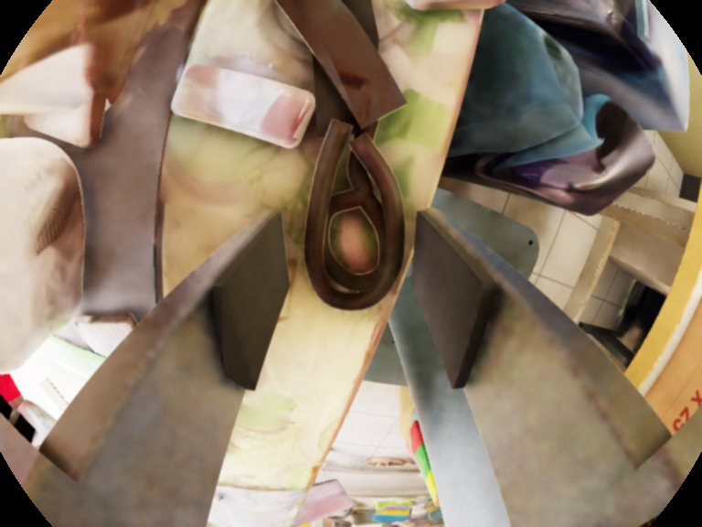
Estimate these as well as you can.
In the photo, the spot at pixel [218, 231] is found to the left of the gripper.
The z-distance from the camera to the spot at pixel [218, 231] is 10.3 cm.
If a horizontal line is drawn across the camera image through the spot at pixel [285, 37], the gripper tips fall below it.
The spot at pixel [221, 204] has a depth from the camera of 9.9 cm.
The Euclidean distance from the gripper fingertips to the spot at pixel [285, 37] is 8.5 cm.
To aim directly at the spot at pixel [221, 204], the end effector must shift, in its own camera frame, up.
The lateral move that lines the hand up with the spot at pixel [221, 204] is 5.1 cm to the left.
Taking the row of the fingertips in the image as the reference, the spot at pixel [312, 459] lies below it.
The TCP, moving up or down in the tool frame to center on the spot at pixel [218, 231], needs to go 0.5 cm up.
